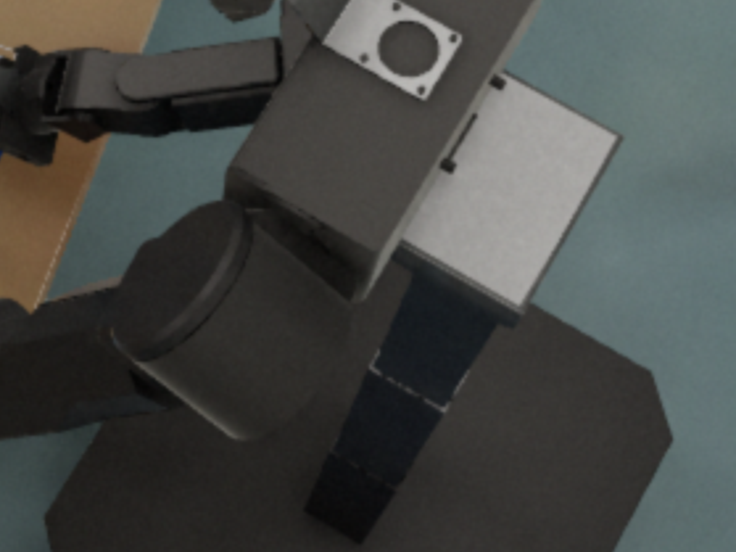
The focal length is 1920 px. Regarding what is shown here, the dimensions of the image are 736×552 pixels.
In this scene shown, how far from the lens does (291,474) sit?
2335 millimetres

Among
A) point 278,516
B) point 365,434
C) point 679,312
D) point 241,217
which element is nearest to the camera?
point 241,217

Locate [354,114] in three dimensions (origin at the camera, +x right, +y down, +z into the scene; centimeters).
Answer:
(-0.8, -10.3, 123.3)

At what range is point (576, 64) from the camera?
2.800 metres

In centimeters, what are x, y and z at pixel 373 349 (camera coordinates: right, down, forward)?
(0.6, 9.1, 239.1)

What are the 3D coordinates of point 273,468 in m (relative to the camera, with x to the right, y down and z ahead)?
(-0.115, 0.233, 2.334)

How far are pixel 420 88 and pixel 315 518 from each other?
3.819 ft

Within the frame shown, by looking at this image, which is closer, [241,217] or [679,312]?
[241,217]

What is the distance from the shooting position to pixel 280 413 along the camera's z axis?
1.214 meters

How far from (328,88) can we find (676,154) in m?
1.607

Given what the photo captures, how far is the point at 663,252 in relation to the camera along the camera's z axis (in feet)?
8.955

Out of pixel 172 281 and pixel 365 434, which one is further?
pixel 365 434

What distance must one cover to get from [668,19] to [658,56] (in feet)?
0.202

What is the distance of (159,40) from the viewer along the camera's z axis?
2.742m

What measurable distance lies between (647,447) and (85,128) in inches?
37.17

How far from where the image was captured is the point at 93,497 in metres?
2.300

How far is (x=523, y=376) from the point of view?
2.402 metres

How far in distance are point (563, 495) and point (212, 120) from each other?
0.835 metres

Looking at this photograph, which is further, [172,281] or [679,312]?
[679,312]

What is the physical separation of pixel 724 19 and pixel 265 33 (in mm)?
668

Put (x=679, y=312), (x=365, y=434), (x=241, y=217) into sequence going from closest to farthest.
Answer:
1. (x=241, y=217)
2. (x=365, y=434)
3. (x=679, y=312)

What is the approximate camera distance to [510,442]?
2.376 m

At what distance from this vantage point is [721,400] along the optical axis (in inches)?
105.33
